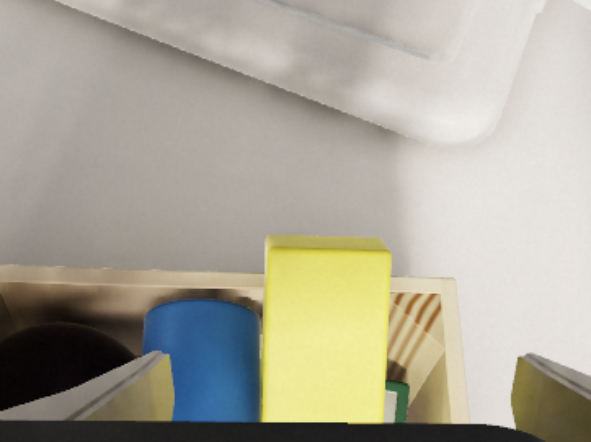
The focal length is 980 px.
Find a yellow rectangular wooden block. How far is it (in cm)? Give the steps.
Location: (307, 287)
Opposite edges: (263, 327), (388, 332)
Span in pixels = sqrt((388 - 263)**2 + (332 - 327)**2) = 125 px
Physical span ~ 2.9 cm
Depth = focal length * physical span / span in pixels = 980 * 2.9 / 125 = 22.7 cm
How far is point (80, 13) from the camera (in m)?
0.354
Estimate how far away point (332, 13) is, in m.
0.350
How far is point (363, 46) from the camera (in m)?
0.338
